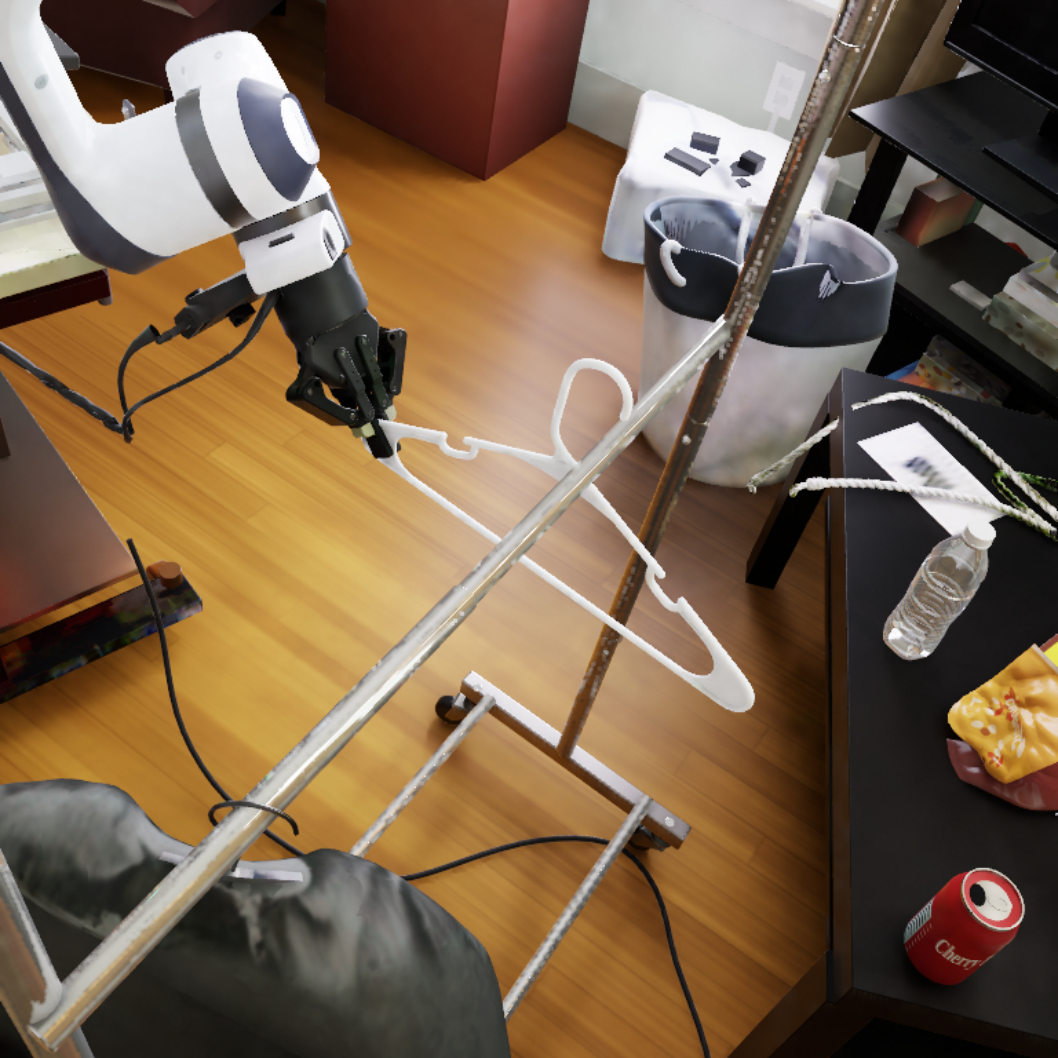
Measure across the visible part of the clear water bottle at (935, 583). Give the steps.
Real span ~ 6.0 cm
Opposite edges: (917, 571), (966, 604)
Span in pixels = sqrt((966 - 917)**2 + (604 - 571)**2) = 59 px
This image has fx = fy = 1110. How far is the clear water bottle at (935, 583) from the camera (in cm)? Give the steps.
Distance from the camera = focal length * real span / span in pixels = 1110 * 6.0 / 59 = 112.9 cm
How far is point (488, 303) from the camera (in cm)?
230.8
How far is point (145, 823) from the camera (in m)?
0.678
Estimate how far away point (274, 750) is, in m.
1.558
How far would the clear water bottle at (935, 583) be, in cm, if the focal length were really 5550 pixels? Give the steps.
Distance from the camera = focal length * real span / span in pixels = 5550 * 6.0 / 59 = 564.4 cm
